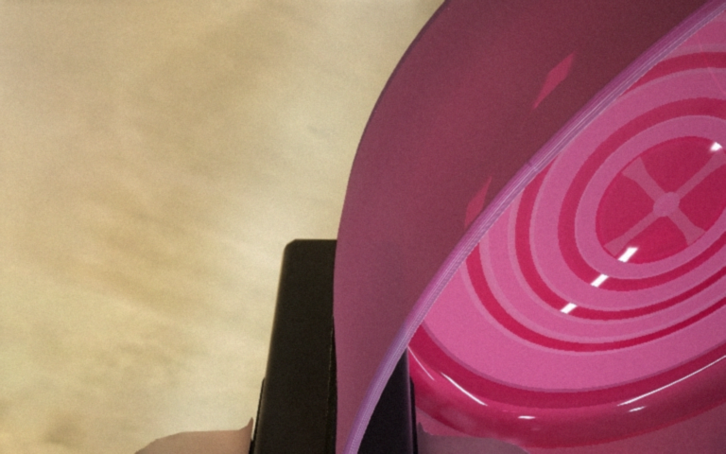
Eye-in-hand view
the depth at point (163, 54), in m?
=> Its depth is about 0.164 metres.
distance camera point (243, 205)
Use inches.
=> It's roughly 7.4 inches from the lens.
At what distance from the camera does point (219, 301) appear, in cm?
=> Roughly 20.3 centimetres.
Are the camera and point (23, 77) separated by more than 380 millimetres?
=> no
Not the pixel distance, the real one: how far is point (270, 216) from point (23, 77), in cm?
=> They're about 6.3 centimetres apart.
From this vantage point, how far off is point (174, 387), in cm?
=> Roughly 21.5 centimetres.
